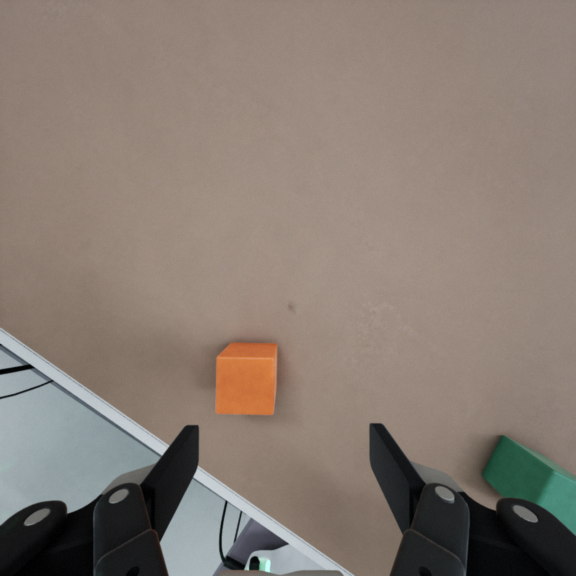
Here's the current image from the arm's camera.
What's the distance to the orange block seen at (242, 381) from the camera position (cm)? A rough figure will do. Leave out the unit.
20
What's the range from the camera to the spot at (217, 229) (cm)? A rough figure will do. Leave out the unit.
24
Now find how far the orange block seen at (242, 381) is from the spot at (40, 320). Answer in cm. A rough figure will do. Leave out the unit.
23
